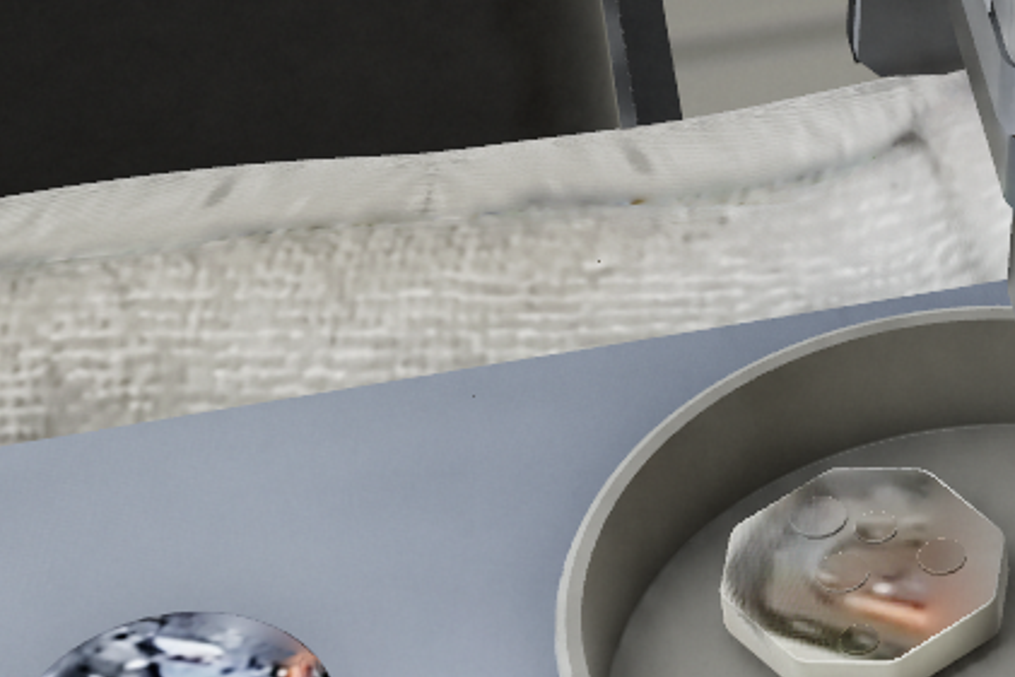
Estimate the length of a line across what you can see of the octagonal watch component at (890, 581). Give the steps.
Actual size ≈ 2.4 cm
Edge pixels: (720, 581), (1007, 581)
Size in the image = 1007 - 720 = 287 px
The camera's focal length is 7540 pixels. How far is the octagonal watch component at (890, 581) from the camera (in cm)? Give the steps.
Depth = focal length · actual size / size in the image = 7540 · 2.4 / 287 = 63.1 cm
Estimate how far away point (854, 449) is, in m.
0.65
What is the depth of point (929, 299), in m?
0.67
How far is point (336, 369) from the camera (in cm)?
73.5
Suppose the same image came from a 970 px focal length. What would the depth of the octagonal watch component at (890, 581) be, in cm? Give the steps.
Depth = focal length · actual size / size in the image = 970 · 2.4 / 287 = 8.1 cm
